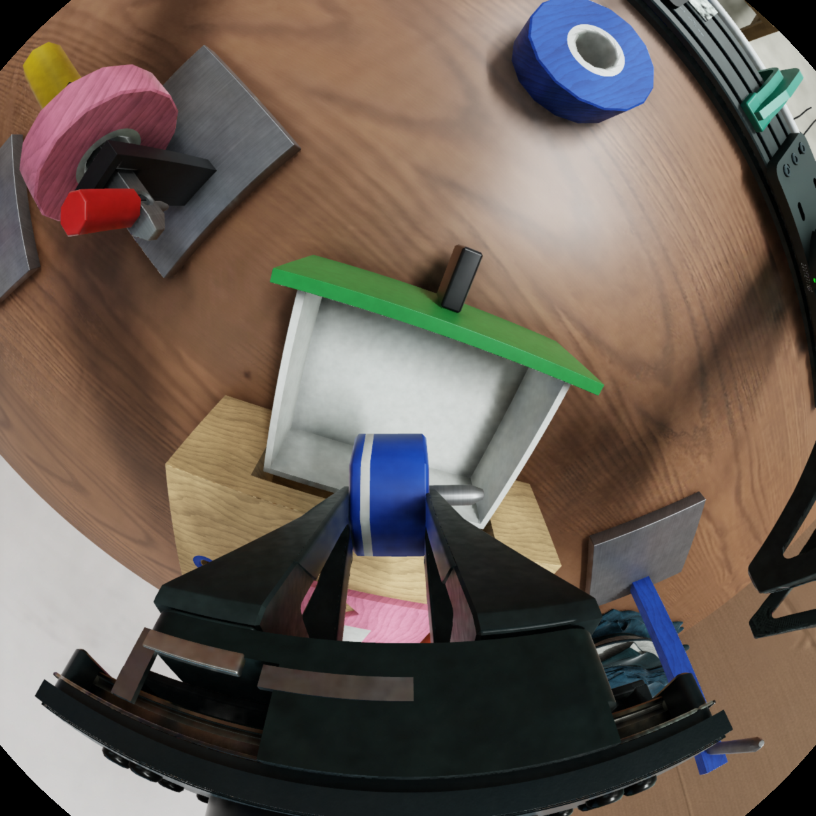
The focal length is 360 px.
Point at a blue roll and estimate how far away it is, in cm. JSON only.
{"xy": [588, 43], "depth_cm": 10.6}
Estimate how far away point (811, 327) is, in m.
0.185
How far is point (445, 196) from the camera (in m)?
0.173
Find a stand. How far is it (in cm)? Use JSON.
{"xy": [633, 546], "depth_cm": 28.7}
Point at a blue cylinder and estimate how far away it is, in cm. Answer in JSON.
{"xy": [394, 504], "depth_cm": 11.2}
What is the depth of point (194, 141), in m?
0.138
